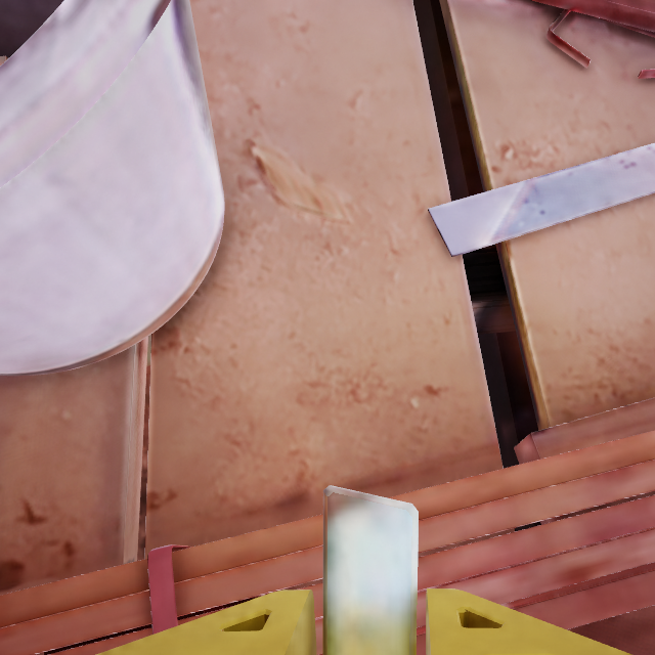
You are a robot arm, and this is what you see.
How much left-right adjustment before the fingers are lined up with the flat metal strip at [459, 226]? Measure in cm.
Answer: Right 4.1 cm
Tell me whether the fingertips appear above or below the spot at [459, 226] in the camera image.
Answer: Below
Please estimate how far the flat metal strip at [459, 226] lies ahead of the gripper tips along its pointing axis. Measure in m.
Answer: About 0.316 m
